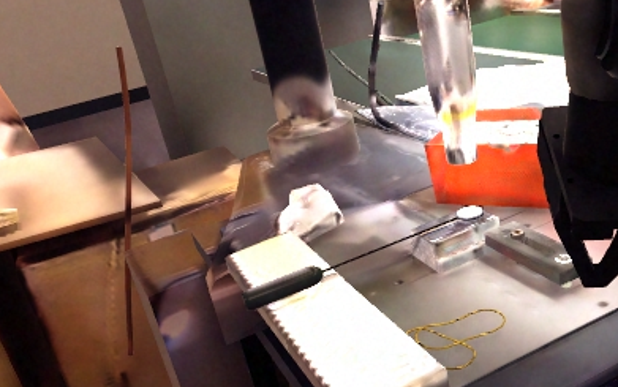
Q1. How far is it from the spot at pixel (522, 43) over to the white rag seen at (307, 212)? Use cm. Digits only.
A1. 107.6

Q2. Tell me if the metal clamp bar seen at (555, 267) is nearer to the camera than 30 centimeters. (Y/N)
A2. N.

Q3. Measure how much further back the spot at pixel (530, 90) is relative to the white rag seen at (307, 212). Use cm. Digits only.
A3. 29.4

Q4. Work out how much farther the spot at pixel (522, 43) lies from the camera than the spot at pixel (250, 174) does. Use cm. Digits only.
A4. 64.7

